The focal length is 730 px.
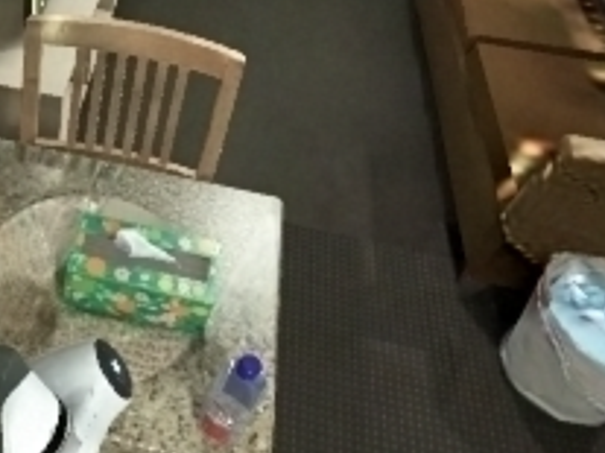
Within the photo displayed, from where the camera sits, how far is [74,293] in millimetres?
1101

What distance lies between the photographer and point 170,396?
109.5 centimetres

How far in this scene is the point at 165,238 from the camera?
1.155 meters

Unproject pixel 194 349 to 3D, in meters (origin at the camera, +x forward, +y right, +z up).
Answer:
(1.158, -0.174, -0.191)

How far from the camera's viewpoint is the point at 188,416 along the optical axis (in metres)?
1.085

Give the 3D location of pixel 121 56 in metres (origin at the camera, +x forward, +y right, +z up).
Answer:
(1.526, -0.386, 0.366)

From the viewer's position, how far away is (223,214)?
1352 millimetres

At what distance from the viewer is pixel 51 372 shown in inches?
28.56

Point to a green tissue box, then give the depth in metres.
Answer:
[132, 296], 1.100 metres

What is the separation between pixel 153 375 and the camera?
1.100 m

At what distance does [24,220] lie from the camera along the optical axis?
119.7 cm

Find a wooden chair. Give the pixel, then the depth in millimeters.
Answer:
[42, 30], 1442 millimeters
